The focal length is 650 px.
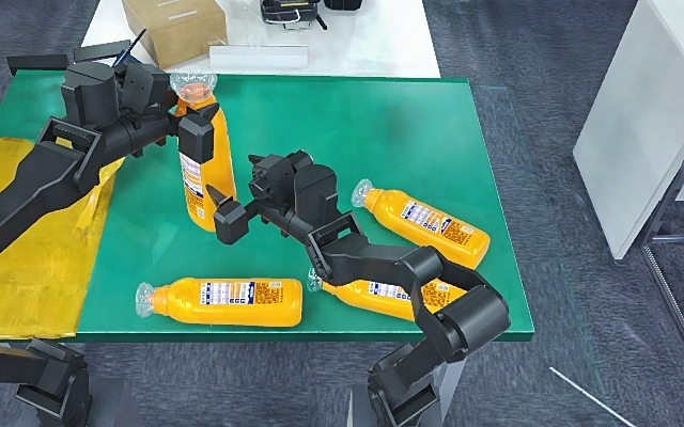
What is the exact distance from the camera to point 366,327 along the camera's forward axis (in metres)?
1.235

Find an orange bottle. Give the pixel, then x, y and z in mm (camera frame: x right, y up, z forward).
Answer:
(231, 304), at (-200, -165, 1180)

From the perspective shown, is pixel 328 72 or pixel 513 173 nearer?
pixel 328 72

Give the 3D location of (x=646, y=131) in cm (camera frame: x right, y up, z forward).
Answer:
(98.9, 26.6, 212.3)

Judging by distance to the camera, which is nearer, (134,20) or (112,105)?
(112,105)

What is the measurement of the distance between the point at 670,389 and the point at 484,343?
1627 mm

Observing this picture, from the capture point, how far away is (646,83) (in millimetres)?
2127

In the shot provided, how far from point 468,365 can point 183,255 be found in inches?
42.08

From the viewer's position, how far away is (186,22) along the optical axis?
1718 mm

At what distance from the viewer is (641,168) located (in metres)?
2.149

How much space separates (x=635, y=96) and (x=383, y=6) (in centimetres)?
90.9

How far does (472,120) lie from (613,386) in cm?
97.6

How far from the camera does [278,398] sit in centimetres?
192.1

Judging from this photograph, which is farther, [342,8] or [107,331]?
[342,8]

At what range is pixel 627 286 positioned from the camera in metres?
2.257

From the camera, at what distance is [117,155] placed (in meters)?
0.834

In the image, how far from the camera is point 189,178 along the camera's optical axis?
1.038 meters

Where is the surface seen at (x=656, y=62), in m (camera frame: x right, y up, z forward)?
(0.996, 0.478, 2.064)
